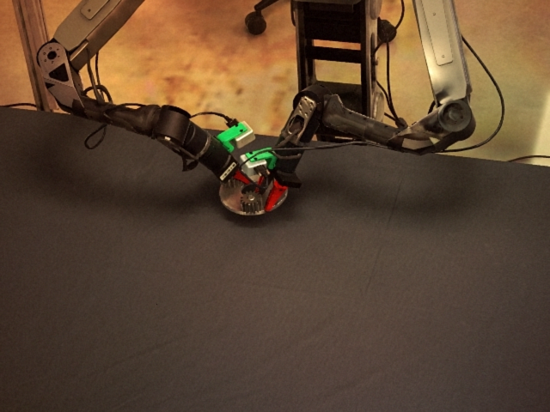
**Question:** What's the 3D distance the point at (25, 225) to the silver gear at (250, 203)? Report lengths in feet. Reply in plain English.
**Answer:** The distance from the point at (25, 225) to the silver gear at (250, 203) is 1.6 ft.

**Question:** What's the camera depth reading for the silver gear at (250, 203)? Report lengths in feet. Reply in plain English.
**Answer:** In this image, the depth of the silver gear at (250, 203) is roughly 10.7 ft.

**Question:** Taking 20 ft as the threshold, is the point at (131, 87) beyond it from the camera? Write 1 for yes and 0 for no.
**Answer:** 0

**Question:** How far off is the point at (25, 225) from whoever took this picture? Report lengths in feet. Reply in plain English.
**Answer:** From the viewpoint of this photo, the point at (25, 225) is 11.1 ft away.

